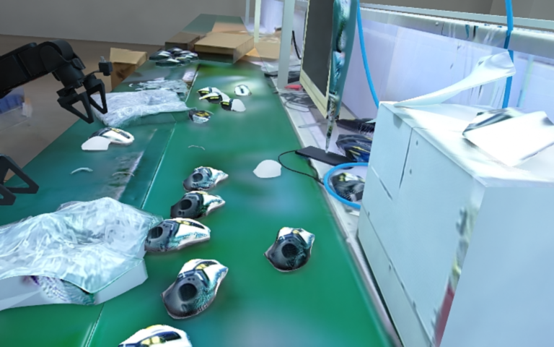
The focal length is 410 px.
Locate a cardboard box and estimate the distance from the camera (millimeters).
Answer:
(225,52), 2542 millimeters

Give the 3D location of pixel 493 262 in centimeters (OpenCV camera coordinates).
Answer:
(21.3, 8.8, 40.4)

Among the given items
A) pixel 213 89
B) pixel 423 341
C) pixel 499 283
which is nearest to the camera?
pixel 499 283

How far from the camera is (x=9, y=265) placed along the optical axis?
575mm

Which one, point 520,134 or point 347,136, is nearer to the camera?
point 520,134

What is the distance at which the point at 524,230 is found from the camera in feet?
1.29

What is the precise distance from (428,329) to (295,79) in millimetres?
1804

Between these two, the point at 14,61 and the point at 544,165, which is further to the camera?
the point at 14,61

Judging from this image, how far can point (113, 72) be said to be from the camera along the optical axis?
231.5cm

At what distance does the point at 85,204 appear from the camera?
74.0 centimetres

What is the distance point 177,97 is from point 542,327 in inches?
53.07

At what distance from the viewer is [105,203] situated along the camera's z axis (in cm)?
74.3

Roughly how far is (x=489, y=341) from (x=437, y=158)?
8.16 inches

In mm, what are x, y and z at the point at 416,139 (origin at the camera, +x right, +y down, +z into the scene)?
(178, -43, 521)

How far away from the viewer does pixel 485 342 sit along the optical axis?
0.45 meters

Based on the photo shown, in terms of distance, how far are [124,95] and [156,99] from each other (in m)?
0.11

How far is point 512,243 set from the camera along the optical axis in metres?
0.40

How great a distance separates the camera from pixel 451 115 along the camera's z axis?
0.62 m
